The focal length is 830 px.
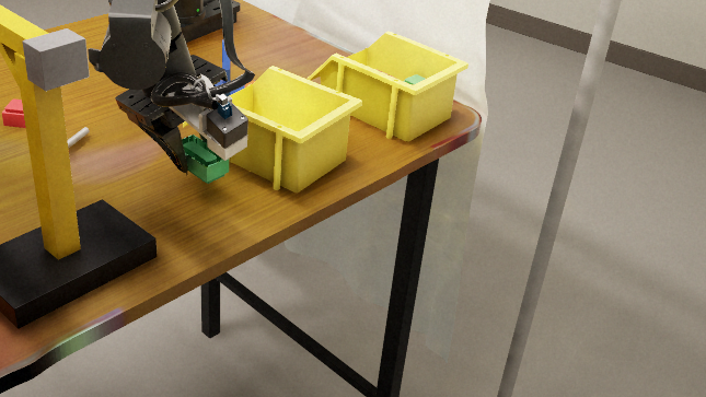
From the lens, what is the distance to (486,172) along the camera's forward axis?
2.413 metres

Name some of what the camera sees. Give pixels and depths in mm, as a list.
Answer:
- yellow bin (417, 104): 1019 mm
- yellow stand (62, 236): 751 mm

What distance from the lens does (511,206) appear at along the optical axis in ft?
7.472

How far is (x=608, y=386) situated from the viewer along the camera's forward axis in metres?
1.748

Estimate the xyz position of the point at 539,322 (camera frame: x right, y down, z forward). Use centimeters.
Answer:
(42.3, 28.1, 189.5)

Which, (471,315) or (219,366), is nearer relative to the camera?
(219,366)

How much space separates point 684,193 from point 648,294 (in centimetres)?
53.0

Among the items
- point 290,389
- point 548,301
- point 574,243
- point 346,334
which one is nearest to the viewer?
point 290,389

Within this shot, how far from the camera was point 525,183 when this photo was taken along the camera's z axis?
7.813 feet

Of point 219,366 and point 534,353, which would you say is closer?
point 219,366

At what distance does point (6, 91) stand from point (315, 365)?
2.957 ft

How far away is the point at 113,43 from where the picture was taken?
0.699 meters

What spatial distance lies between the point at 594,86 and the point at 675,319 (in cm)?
106.3

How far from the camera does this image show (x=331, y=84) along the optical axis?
1.084 meters

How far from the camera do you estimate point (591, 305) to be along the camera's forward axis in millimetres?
1959

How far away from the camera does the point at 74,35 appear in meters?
0.639

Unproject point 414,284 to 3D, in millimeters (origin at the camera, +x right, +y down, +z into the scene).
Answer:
(93, 131, 1258)

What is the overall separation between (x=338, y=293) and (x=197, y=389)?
422 mm
